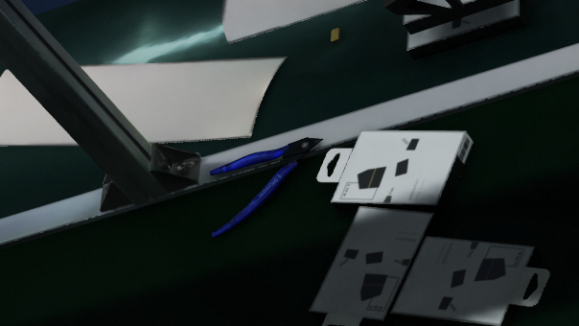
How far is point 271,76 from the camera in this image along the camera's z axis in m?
3.210

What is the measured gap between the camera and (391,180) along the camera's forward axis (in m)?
3.003

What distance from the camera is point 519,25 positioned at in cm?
306.5

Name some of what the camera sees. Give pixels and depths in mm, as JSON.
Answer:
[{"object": "white box", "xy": [435, 168], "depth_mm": 2983}, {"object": "blue handled cutters", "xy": [299, 149], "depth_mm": 3109}]

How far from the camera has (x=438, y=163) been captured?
9.793ft

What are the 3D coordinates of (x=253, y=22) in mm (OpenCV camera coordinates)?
(-41, -159, 3281)

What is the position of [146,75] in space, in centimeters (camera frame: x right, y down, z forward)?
(-16.4, -10.0, 331.6)

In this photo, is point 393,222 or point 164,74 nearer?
point 393,222

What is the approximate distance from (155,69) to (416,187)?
45.9cm

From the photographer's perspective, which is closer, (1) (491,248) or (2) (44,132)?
(1) (491,248)

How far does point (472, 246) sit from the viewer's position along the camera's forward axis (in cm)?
289.1

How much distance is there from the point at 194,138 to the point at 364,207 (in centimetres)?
29.1

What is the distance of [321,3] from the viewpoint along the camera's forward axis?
324.5 cm

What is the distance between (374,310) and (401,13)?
0.331 meters

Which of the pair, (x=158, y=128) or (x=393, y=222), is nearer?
(x=393, y=222)

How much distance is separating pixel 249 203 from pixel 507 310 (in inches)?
15.49

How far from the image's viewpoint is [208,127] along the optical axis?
10.532 feet

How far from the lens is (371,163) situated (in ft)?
9.949
